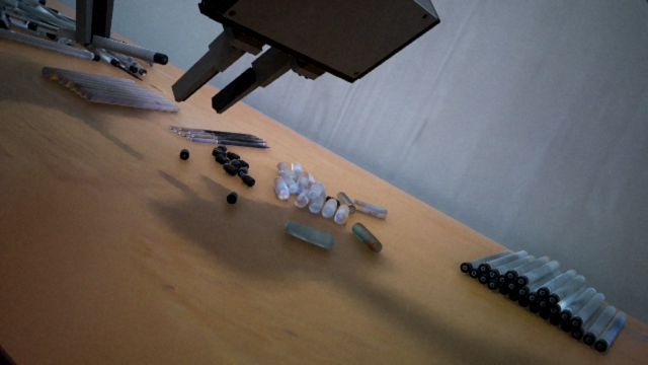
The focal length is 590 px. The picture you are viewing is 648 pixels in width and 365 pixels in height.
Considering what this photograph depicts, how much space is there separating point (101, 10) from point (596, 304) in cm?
51.4

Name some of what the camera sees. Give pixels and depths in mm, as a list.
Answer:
- short cylinder (304,230): 434 mm
- grey tube (593,331): 491 mm

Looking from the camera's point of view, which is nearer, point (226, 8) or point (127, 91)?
point (226, 8)

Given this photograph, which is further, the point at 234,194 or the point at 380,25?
the point at 234,194

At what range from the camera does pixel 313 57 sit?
16.15 inches

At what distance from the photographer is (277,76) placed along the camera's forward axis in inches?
17.26

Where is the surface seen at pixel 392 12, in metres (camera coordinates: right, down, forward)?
(0.046, -0.113, 0.393)

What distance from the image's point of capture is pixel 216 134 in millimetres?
614

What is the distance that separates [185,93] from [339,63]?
114 mm

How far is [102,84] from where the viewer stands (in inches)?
23.89

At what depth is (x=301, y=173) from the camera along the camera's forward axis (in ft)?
1.89

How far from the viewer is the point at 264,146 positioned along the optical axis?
0.67m

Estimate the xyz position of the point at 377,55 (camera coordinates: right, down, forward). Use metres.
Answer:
(0.039, -0.094, 0.435)

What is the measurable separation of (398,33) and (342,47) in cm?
4.2

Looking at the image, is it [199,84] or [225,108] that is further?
[225,108]

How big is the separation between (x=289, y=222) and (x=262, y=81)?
0.11 metres

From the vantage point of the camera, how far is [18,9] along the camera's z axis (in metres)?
0.76

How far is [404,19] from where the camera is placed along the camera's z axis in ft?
1.33
